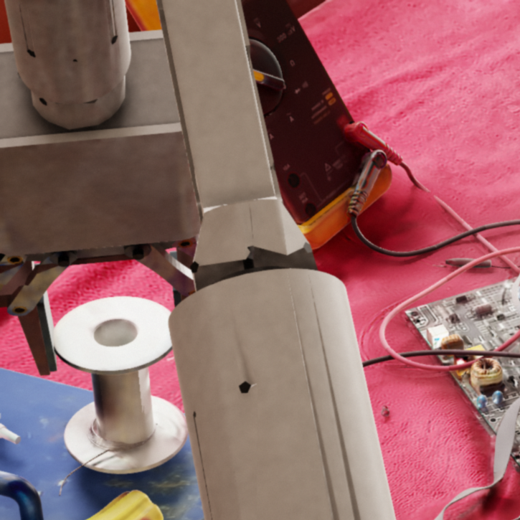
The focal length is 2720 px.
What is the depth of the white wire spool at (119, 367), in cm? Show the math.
Actual span: about 7.5 cm
Edge pixels: (117, 296), (123, 474)
Apparent span = sqrt((123 - 117)^2 + (474 - 296)^2) = 178 px
Depth = focal length * actual span / apparent span = 2720 * 7.5 / 178 = 114.6 cm
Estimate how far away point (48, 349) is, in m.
1.115
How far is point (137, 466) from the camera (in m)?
1.139
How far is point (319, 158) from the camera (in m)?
1.509
